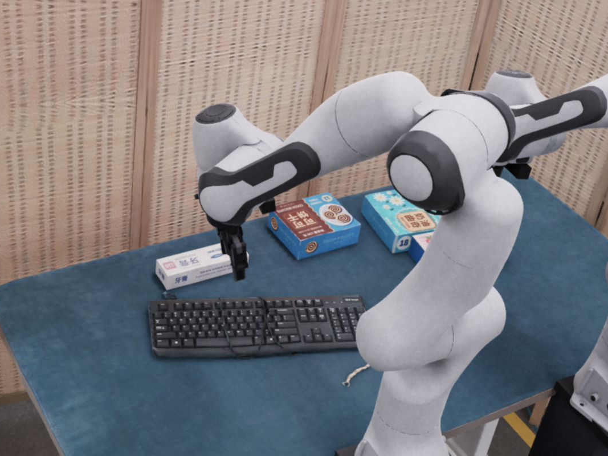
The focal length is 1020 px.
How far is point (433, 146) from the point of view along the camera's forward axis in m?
1.318

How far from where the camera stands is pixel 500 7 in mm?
2731

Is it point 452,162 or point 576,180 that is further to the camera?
point 576,180

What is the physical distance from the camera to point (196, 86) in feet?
7.824

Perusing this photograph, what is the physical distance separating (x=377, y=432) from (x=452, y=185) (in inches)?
21.73

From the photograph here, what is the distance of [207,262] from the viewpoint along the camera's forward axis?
214.0 cm

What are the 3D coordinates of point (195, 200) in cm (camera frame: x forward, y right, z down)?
(259.3, -27.5, -7.0)

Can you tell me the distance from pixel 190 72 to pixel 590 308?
104.2 cm

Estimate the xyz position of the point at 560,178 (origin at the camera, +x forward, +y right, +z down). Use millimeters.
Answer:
(2728, 684, -131)

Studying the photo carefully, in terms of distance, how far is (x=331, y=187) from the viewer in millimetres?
2823

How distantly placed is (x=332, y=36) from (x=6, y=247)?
3.068ft

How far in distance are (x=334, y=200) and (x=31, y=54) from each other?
0.741 metres

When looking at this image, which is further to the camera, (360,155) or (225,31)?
(225,31)

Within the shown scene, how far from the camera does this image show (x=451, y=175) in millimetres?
1323

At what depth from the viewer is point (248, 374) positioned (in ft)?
6.395

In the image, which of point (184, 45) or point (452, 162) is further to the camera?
point (184, 45)

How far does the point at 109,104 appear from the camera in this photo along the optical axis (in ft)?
7.499
